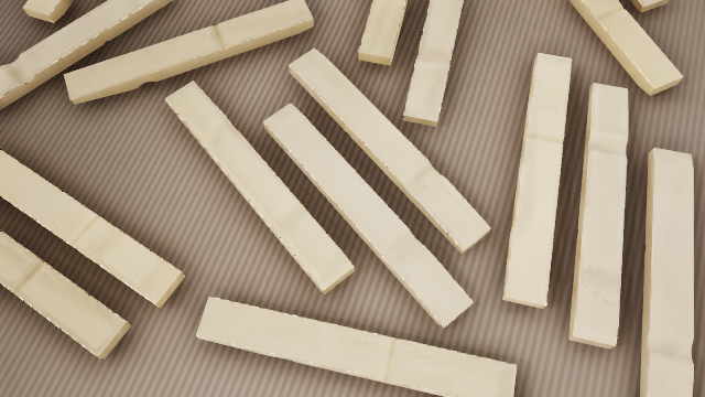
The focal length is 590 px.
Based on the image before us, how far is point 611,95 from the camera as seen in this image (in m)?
0.166

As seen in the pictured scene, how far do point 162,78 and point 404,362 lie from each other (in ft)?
0.353

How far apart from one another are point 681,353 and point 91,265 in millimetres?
145

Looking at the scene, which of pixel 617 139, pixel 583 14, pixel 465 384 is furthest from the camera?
pixel 583 14

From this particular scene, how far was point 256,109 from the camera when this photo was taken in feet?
0.563

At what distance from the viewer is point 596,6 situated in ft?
0.583

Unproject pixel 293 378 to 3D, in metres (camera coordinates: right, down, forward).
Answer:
(-0.014, 0.042, 0.140)

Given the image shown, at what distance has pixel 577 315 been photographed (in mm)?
139

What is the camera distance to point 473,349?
0.464 feet

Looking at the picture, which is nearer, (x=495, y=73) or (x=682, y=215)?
(x=682, y=215)

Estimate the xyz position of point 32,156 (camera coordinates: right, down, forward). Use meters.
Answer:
(-0.090, -0.012, 0.167)

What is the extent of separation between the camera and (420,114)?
16.6 cm

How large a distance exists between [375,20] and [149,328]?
4.22 inches

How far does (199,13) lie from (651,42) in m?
0.136

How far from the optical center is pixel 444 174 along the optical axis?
0.161 meters

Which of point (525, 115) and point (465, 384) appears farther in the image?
point (525, 115)

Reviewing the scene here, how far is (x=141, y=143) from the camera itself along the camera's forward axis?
16.8 centimetres

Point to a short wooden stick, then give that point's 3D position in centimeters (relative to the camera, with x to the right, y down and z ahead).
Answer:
(527,235), at (4.4, 0.9, 14.8)
